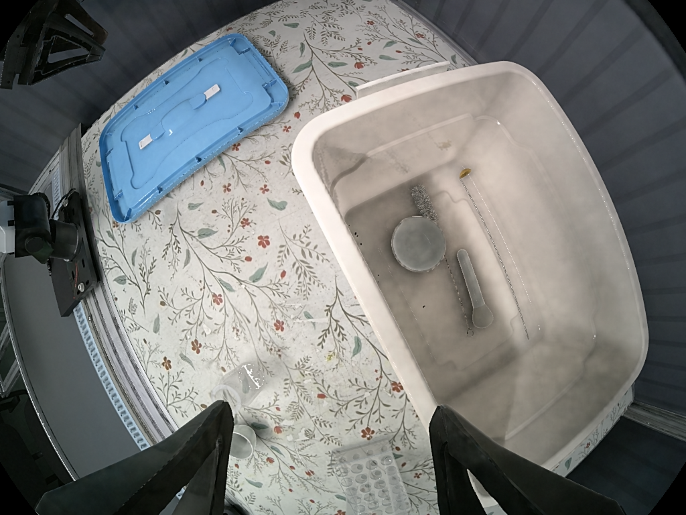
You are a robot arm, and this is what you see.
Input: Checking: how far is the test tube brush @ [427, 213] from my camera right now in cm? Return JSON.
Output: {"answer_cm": 32.2}
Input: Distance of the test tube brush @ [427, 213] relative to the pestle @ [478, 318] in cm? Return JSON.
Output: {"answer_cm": 14.1}
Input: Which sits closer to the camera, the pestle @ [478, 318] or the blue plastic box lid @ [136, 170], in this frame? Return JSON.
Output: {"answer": "pestle"}
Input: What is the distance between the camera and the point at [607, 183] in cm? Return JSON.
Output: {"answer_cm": 27.2}
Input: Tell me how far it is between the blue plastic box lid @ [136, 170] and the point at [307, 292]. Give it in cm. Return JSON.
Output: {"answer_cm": 34.5}
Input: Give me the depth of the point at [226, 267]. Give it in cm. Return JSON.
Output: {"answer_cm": 33.0}
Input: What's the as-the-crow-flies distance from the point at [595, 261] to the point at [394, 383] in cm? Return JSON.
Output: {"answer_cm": 26.7}
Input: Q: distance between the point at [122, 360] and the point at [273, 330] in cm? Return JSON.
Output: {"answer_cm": 27.6}
